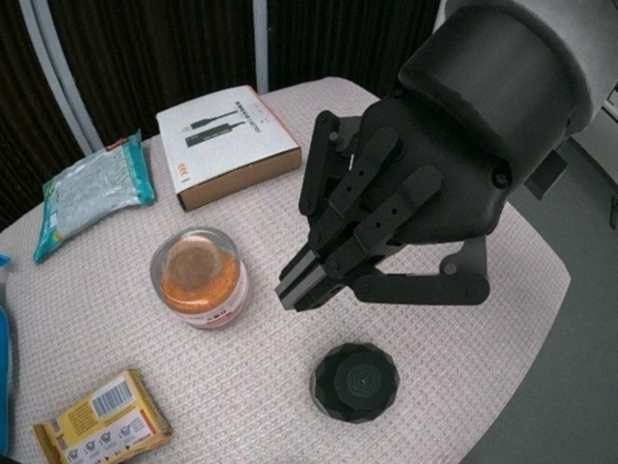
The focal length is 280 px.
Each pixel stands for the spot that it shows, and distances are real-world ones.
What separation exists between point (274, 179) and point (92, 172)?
0.286 metres

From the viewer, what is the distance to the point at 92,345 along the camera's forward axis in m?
0.228

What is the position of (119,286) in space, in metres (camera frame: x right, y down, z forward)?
(-0.225, 0.065, 0.272)

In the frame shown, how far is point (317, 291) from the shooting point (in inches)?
5.55

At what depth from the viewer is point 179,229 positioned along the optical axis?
322 mm

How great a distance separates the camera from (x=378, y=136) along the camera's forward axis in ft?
0.368

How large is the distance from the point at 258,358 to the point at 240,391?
38 mm

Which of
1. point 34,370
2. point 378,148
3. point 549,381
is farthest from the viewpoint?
point 549,381

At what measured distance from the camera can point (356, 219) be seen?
5.29 inches

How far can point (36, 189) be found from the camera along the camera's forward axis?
1.489 feet

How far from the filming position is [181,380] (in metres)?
0.225

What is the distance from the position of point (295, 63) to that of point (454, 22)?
29.12 inches

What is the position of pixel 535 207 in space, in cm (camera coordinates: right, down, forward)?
(143.2, -15.6, 134.2)

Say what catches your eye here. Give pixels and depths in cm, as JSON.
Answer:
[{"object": "black dice cup", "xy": [358, 389], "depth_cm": 17.6}, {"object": "yellow box", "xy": [118, 431], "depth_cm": 16.9}, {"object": "white cardboard box", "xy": [213, 130], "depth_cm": 36.9}, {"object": "clear plastic jar", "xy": [200, 262], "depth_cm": 22.7}]

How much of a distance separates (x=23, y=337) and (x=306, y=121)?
0.565 meters

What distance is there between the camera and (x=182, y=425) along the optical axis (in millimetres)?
199

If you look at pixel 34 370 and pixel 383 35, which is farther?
pixel 383 35

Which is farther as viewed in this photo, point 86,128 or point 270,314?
point 86,128
